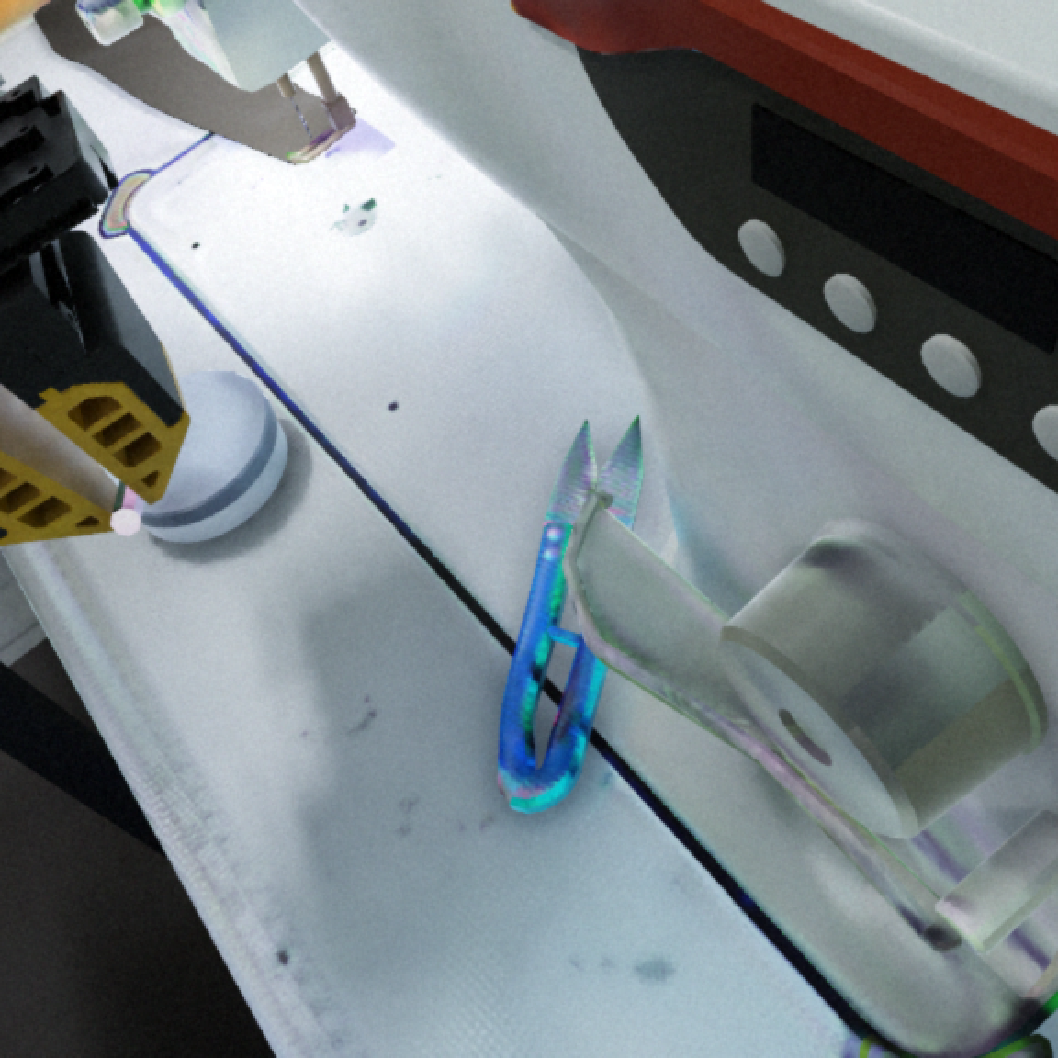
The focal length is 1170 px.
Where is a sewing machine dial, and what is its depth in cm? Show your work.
Position in the image: (886, 746)
Edges: (779, 574), (986, 781)
Size in the image = √((986 - 779)² + (781 - 574)²) = 293 px
Physical size ≈ 5.0 cm
Distance from the camera = focal length × physical size / size in the image = 1170 × 5.0 / 293 = 20.0 cm
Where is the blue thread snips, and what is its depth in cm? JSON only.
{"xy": [524, 689], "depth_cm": 35.1}
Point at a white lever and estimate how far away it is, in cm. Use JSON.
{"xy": [660, 607], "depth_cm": 27.2}
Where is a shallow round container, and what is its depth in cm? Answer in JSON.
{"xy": [234, 511], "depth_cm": 42.6}
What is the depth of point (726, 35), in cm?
16.4
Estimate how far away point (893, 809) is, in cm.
20.4
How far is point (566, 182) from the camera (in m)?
0.236
